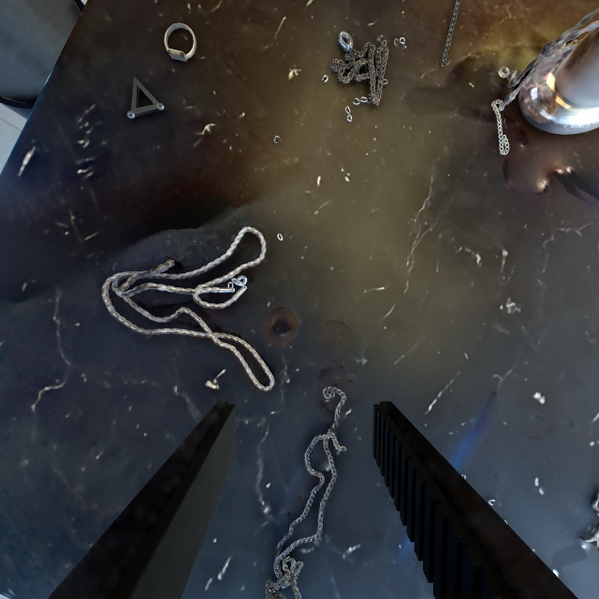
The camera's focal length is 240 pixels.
the triangle pendant at pixel (x=136, y=108) further than 34 centimetres from cam no
the bunched chain at pixel (x=333, y=64) further than 8 centimetres from cam yes
the silver rope chain at pixel (x=155, y=271) further than 5.6 centimetres from cam yes
the spot at pixel (x=473, y=277) further than 10 centimetres from cam yes
the spot at pixel (x=58, y=506) further than 10 centimetres from cam yes
the spot at pixel (x=86, y=362) further than 9.3 centimetres from cam yes
depth of the spot at pixel (x=162, y=68) 13.9 centimetres
What distance is the spot at pixel (x=152, y=85) from the camera at? 13.9 centimetres
